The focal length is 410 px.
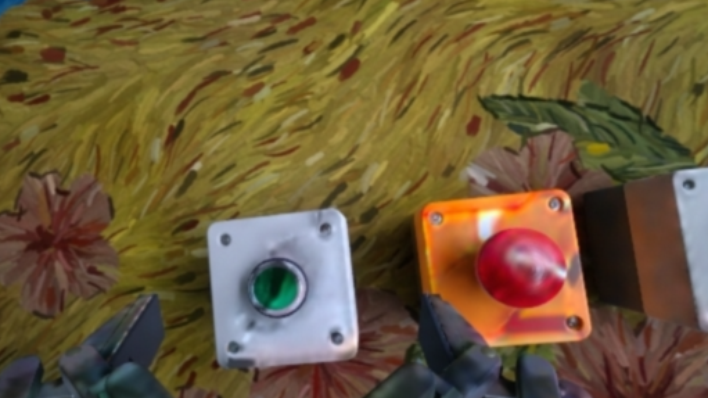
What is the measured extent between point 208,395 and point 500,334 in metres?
0.199

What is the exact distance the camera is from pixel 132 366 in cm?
9.0

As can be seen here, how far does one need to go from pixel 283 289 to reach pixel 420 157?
0.466 feet

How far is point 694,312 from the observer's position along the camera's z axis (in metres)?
0.195

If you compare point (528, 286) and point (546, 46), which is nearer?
point (528, 286)

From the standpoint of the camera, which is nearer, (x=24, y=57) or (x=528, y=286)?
(x=528, y=286)

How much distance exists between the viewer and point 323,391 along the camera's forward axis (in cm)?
27.2

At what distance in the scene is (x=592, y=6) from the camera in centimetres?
29.3

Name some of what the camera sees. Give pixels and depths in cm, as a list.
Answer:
- orange-topped button box (525,253): 18.6 cm
- grey button box (301,271): 19.8 cm

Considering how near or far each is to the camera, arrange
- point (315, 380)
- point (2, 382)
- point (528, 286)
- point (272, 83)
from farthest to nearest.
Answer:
1. point (272, 83)
2. point (315, 380)
3. point (528, 286)
4. point (2, 382)

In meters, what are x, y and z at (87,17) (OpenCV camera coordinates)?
(-0.211, -0.144, 0.306)

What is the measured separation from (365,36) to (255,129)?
0.341 ft

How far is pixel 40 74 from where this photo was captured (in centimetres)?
30.2

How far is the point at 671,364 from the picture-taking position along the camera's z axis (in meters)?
0.268

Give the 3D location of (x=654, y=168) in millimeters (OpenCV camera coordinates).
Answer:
(194, -20, 281)

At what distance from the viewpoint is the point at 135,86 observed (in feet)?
0.980

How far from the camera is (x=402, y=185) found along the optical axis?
0.933 feet

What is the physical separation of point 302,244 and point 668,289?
0.589 ft
